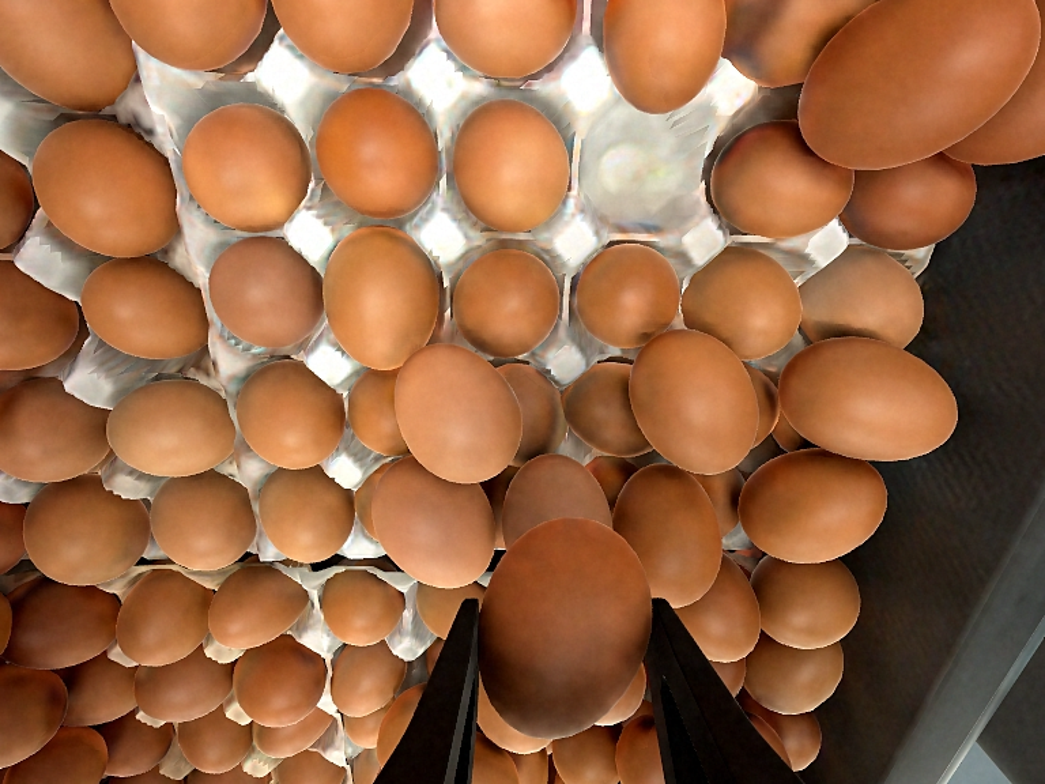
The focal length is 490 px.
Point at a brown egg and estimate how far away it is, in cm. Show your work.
Position in the image: (561, 625)
Opposite edges: (481, 608), (646, 649)
Size in pixels = √((646 − 481)² + (649 − 608)²) = 170 px
Actual size ≈ 3.5 cm
Distance from the camera = focal length × actual size / size in pixels = 490 × 3.5 / 170 = 10.1 cm
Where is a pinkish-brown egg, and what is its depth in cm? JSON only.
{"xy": [252, 285], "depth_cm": 17.3}
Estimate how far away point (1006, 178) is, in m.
0.168
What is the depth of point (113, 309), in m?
0.177
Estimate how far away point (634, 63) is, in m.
0.149
